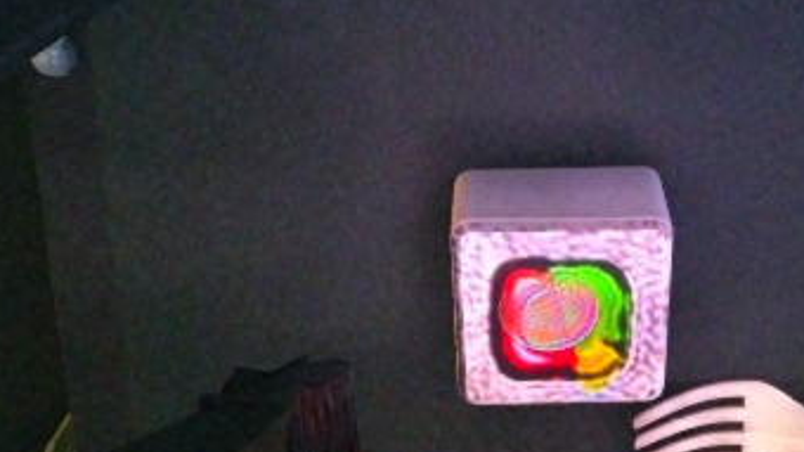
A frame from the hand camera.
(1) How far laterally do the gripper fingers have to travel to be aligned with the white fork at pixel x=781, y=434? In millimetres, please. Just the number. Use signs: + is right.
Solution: +45
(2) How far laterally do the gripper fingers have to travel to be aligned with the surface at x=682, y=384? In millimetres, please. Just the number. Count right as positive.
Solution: +25
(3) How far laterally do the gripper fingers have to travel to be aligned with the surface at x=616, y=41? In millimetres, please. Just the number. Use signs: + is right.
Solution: +7
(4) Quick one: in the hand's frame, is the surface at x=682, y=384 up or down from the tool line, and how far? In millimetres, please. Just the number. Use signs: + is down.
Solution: +29
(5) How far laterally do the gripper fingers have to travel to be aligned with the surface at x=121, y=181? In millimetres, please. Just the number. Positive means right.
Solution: -82
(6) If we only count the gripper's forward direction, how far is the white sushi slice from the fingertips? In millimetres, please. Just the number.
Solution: 36
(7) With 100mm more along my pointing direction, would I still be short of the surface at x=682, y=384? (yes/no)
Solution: No.
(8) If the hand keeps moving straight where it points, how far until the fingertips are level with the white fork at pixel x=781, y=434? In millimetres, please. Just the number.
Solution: 63
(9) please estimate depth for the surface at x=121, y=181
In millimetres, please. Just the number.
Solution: 204
